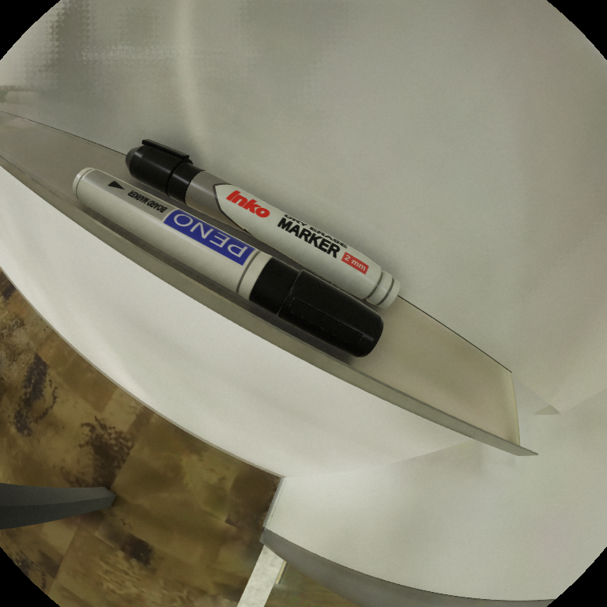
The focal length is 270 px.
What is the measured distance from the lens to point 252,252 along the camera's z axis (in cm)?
8.0

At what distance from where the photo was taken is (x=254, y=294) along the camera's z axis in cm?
7.9

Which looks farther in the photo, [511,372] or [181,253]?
[511,372]

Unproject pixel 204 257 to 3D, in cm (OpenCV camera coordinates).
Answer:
(-3.0, -1.4, 7.7)

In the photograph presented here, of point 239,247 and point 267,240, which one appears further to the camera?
point 267,240

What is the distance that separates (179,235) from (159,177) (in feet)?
0.135

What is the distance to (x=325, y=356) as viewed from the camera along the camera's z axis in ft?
0.243

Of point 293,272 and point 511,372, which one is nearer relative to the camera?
point 293,272

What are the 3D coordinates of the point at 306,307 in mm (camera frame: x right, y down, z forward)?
(1, 1, 77)

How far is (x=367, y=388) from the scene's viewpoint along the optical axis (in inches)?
3.30

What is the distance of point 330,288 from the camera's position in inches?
3.22

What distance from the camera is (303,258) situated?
10.1cm

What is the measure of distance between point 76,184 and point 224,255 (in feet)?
0.251

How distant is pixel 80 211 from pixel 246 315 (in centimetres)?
7.3

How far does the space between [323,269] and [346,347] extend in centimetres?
3.3

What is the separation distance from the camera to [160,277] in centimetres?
8.0

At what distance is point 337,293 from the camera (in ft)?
0.266
